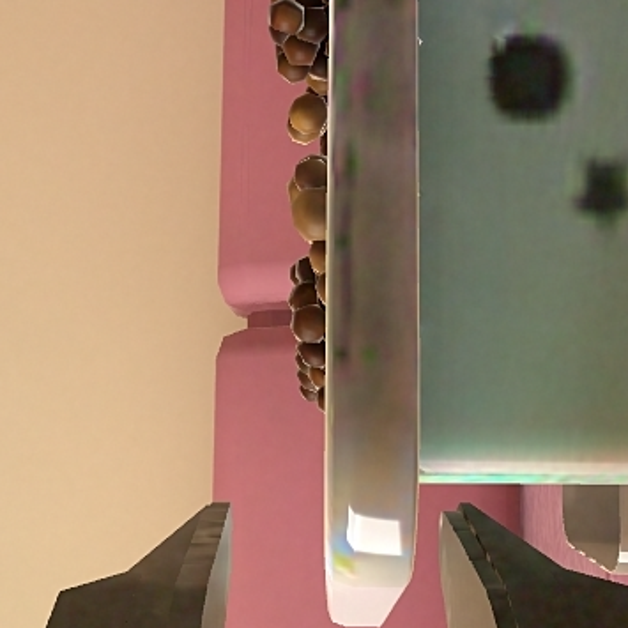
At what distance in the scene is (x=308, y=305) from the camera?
242 millimetres

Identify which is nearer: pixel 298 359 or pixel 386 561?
pixel 386 561

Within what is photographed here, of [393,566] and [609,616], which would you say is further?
[393,566]

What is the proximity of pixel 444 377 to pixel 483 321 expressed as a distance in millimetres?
11

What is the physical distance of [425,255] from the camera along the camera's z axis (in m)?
0.21

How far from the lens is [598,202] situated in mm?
208

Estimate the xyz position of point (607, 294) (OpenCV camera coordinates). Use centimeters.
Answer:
(4.6, -0.3, 20.7)

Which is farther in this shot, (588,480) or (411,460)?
(588,480)

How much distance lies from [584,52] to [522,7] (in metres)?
0.01

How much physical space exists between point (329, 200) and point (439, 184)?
0.121 feet

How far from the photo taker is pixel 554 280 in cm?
20.7

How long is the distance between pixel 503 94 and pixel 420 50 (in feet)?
0.05

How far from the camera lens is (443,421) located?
0.21m

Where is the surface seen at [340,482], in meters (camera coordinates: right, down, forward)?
(0.003, 0.021, 0.167)

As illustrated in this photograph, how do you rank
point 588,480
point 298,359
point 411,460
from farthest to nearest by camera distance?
point 298,359, point 588,480, point 411,460

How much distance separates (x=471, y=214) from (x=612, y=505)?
500 millimetres

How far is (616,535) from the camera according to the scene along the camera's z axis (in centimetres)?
66.8

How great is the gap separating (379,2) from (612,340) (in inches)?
2.55

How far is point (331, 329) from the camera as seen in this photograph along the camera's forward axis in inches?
6.67

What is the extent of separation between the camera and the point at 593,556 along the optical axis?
0.61 metres

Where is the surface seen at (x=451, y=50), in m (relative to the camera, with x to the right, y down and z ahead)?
(0.022, -0.041, 0.209)

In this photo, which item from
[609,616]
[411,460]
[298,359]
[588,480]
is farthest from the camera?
[298,359]

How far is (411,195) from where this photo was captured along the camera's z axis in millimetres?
173
